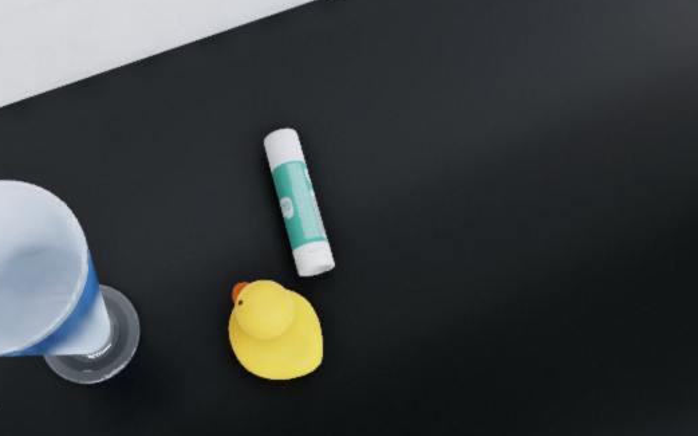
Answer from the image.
1. Distance of the blue cup at (48, 302) from the lens? Round it.
8 in
2. Distance of the yellow rubber duck at (259, 313) from the lens? Round it.
9 in
3. Distance of the surface at (387, 187) from the lens? Round it.
12 in
4. Distance of the surface at (468, 110) from the lens? Round it.
13 in
5. Distance of the surface at (397, 51) from the lens? Round it.
14 in
6. Distance of the surface at (102, 243) from the lens? Round it.
10 in
7. Please tell me the depth of the surface at (635, 101) as seen from the camera. Round it.
15 in
